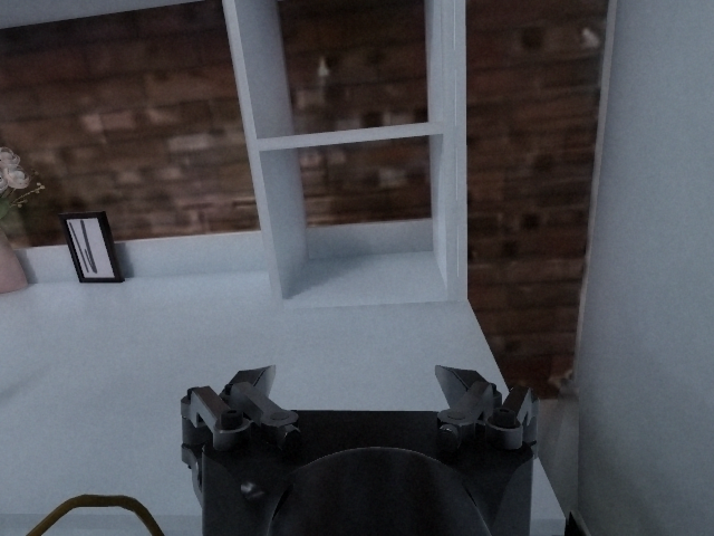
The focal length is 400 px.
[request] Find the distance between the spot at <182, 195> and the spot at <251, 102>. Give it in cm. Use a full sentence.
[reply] A straight line from the spot at <182, 195> to the spot at <251, 102> would be 44.9 cm long.
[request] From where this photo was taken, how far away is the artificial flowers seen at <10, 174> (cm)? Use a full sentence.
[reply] The distance from the camera to the artificial flowers seen at <10, 174> comes out to 78.8 cm.
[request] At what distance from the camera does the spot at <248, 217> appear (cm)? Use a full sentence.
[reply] The z-distance from the camera to the spot at <248, 217> is 91.7 cm.
